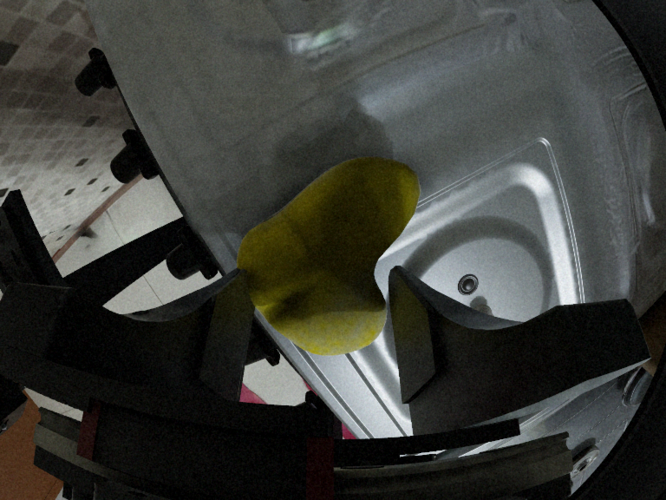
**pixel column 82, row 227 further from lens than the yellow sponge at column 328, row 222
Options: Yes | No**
Yes

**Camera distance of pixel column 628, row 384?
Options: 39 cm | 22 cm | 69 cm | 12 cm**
22 cm

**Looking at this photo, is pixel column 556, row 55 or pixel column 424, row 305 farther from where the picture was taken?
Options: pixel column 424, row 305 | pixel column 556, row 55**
pixel column 556, row 55

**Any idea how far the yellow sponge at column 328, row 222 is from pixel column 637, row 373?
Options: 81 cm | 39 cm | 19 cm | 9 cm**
39 cm

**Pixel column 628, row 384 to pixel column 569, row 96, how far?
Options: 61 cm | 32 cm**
32 cm

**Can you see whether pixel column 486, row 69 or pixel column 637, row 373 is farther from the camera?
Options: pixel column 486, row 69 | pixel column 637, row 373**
pixel column 637, row 373

